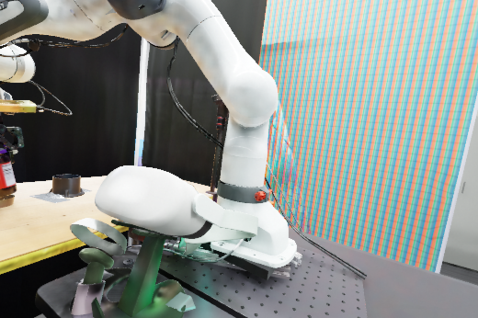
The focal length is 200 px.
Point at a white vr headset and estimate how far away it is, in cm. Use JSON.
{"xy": [159, 209], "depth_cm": 26.7}
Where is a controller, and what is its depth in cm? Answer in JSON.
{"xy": [96, 266], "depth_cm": 31.6}
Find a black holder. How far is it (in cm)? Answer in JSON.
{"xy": [63, 181], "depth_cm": 71.4}
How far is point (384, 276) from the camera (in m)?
0.515
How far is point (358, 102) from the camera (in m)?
1.088
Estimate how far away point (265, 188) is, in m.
0.484
